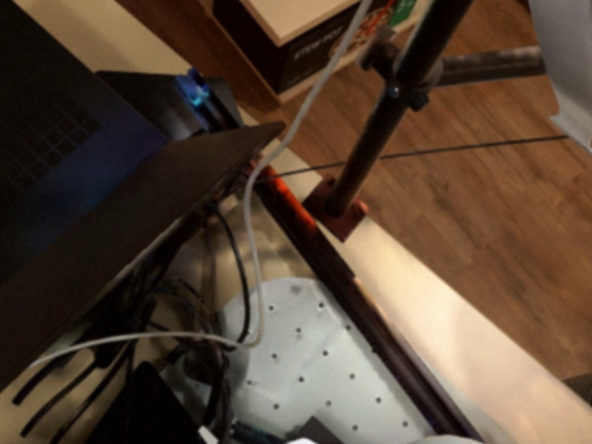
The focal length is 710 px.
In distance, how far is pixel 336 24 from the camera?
159.3cm

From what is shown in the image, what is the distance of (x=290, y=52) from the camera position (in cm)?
155.6

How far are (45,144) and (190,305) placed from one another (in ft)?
0.80

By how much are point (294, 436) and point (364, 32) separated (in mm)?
1207

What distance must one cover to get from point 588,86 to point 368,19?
1462 millimetres

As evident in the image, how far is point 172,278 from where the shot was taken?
0.83 metres

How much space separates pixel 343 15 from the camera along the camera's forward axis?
1593 mm

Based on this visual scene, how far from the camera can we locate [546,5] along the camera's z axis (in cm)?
28.2

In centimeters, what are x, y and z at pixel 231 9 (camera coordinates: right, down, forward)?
(-15.4, -50.5, 167.2)

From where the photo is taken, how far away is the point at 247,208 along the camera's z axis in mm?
572

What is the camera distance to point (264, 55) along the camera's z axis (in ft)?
5.46

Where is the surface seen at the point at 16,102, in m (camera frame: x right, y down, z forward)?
(-0.313, -0.134, 0.774)

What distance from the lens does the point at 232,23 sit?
1.71 m

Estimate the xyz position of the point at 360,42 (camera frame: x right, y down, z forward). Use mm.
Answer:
(162, -452, 1793)

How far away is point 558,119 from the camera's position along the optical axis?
14.54 inches

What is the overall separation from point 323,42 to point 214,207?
35.35 inches
